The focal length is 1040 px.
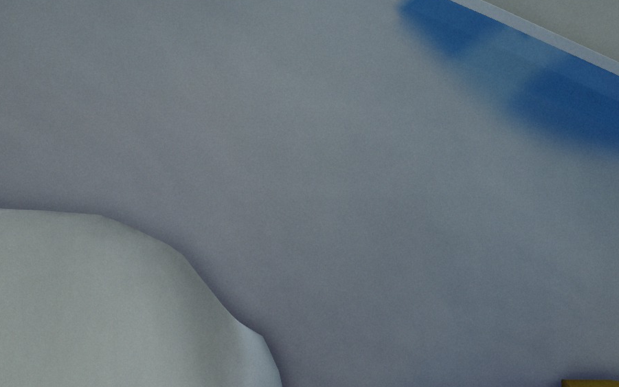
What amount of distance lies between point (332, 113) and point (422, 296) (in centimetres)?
1.8

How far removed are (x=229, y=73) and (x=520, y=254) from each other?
0.100ft

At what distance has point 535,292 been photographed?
0.298ft

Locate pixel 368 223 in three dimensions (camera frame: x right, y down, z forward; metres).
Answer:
(0.005, 0.003, 0.092)

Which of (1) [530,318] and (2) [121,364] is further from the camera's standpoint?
(1) [530,318]

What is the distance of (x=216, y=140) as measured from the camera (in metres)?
0.093

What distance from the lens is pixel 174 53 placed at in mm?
93

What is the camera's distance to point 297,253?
9.2cm

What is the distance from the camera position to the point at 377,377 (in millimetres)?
93

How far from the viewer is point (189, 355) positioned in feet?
0.215

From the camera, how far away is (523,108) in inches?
3.60

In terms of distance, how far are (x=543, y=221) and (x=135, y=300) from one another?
0.043 m

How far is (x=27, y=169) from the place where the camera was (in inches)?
3.69

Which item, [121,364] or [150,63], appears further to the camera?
[150,63]

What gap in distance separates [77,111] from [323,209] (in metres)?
0.023

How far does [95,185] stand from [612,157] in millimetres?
46

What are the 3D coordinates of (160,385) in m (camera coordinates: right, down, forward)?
(-0.009, 0.011, 0.061)

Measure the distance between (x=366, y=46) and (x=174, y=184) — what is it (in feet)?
0.069

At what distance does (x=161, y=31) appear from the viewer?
3.65 inches

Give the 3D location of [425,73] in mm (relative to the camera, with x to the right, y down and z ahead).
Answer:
(10, -11, 92)

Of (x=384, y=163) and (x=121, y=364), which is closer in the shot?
(x=121, y=364)
